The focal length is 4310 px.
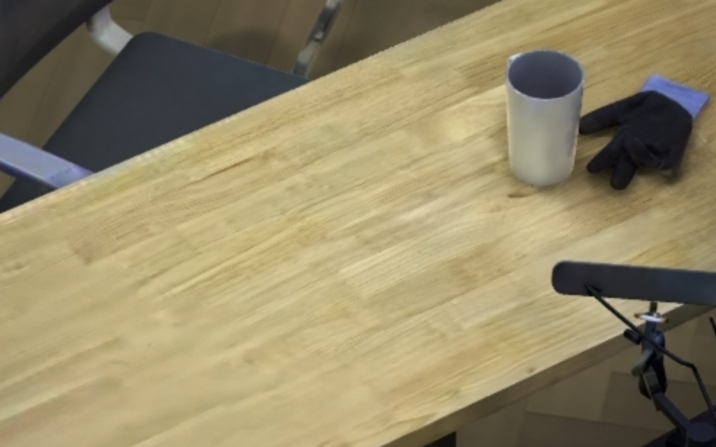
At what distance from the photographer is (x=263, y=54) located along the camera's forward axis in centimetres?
583.4

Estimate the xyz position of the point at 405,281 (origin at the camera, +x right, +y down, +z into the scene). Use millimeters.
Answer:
(49, 60, 4487)

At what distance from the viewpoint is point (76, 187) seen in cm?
459.6

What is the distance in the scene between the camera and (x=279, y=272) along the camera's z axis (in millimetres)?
4497

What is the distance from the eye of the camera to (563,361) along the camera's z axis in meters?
4.40

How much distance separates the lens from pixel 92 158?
5000mm

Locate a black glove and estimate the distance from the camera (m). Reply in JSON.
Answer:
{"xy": [645, 133], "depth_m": 4.643}

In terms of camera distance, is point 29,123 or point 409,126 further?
point 29,123

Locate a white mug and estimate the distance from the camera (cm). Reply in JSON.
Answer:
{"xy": [551, 126], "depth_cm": 453.4}

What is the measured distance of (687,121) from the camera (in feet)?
15.28

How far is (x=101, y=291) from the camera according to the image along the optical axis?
14.679ft

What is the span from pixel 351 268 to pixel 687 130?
0.42 meters

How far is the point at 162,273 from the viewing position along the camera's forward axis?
4495 mm

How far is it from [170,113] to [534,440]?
627mm

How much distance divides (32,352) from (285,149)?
40.7cm

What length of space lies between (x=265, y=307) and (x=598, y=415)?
3.121 feet

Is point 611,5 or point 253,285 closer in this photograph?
point 253,285

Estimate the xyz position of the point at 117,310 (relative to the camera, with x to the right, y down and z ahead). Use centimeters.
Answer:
(-24.8, 9.0, 445.3)

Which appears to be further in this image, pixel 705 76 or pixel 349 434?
pixel 705 76
